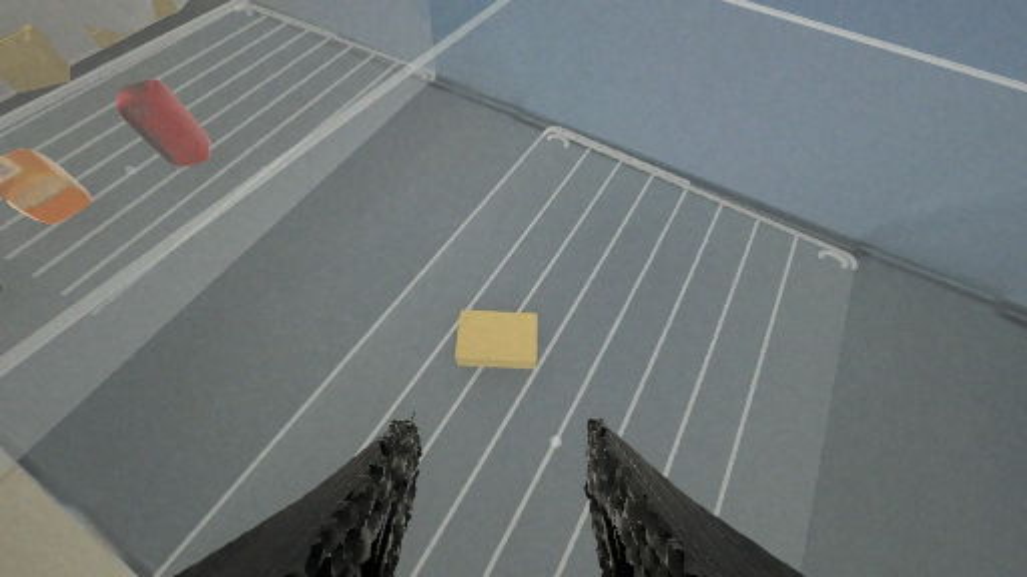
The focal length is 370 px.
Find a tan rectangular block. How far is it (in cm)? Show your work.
Pixel: (474, 335)
Opposite edges: (457, 337), (537, 341)
Apparent span = sqrt((537 - 457)^2 + (341 - 337)^2) = 80 px
Actual span ≈ 3.2 cm
Distance = focal length * actual span / apparent span = 370 * 3.2 / 80 = 14.8 cm
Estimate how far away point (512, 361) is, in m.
0.146
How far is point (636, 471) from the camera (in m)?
0.069
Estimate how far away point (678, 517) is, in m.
0.055
